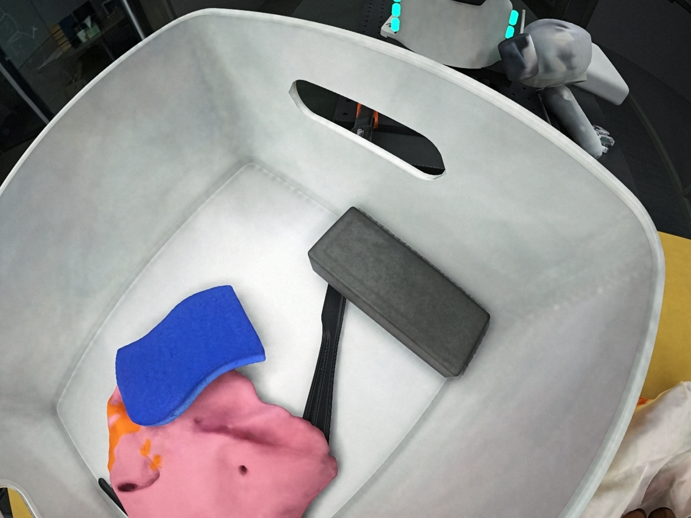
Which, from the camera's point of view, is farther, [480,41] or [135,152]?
[480,41]

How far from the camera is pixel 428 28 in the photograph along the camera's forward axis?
267mm

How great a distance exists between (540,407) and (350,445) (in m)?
0.141

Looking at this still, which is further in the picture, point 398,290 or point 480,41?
point 480,41

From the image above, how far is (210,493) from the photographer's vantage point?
136 millimetres

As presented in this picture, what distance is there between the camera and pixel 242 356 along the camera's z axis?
178 mm

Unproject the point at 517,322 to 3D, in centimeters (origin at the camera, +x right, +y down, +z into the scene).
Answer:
(10.2, 3.8, 15.4)

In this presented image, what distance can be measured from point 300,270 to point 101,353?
0.214m

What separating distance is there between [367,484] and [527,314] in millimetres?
156

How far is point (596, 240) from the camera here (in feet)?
0.298

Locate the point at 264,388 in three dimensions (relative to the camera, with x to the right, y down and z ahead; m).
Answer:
(-0.059, 0.095, 0.198)

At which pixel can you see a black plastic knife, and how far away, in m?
[318, 413], 0.186 m

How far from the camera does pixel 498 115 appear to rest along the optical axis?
88mm

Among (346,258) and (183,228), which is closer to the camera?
(346,258)

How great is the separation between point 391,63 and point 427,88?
18mm

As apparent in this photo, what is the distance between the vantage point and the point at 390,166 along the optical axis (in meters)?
0.156

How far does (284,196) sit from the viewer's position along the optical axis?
0.256 meters

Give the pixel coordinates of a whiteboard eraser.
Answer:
(440, 332)

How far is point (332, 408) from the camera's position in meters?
0.192
